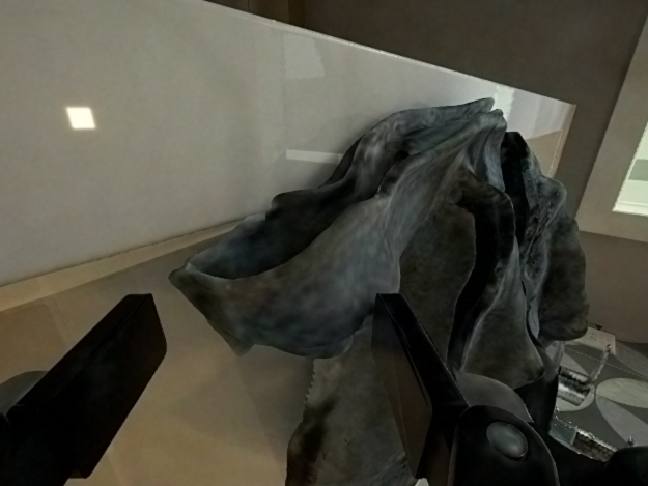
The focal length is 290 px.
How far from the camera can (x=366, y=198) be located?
4.53 inches

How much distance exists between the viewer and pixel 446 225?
12.5 centimetres

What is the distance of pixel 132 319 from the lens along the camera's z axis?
7.0 cm

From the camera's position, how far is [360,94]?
0.108 metres

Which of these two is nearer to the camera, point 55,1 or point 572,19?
point 55,1

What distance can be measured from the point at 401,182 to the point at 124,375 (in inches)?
3.60

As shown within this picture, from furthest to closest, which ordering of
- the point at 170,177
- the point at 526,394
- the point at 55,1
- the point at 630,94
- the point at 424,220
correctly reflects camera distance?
1. the point at 630,94
2. the point at 526,394
3. the point at 424,220
4. the point at 170,177
5. the point at 55,1

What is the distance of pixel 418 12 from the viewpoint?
2.700ft

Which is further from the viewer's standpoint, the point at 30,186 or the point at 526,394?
the point at 526,394

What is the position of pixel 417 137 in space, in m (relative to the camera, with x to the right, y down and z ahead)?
(0.034, -0.039, 0.110)

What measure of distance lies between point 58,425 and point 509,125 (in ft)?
1.167

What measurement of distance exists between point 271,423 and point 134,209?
0.515ft

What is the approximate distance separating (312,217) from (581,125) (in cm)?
85.8

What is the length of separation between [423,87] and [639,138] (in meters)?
0.780

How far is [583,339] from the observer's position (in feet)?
2.348

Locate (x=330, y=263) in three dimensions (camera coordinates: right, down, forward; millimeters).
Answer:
(1, 5, 74)

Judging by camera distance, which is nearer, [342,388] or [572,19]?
[342,388]

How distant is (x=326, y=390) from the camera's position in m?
0.125

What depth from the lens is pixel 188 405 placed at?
170 millimetres

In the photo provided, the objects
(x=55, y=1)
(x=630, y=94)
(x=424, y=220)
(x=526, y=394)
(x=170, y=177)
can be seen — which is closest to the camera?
(x=55, y=1)

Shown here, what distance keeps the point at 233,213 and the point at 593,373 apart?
0.639 meters

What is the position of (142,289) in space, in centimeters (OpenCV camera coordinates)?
(-9.0, 2.3, 14.0)

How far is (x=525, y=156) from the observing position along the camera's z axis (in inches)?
6.94
